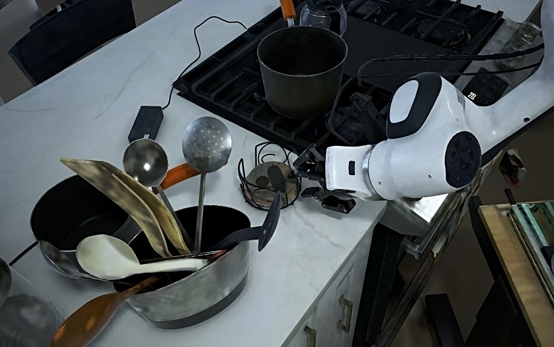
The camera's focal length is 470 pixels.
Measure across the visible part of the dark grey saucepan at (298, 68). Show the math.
Physical span ≈ 21.6 cm
Opposite edges: (278, 113), (318, 27)
Apparent span = √((318 - 278)² + (113 - 27)²) = 95 px
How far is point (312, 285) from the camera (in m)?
0.80
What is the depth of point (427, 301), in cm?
161.0
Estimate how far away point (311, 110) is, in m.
1.01
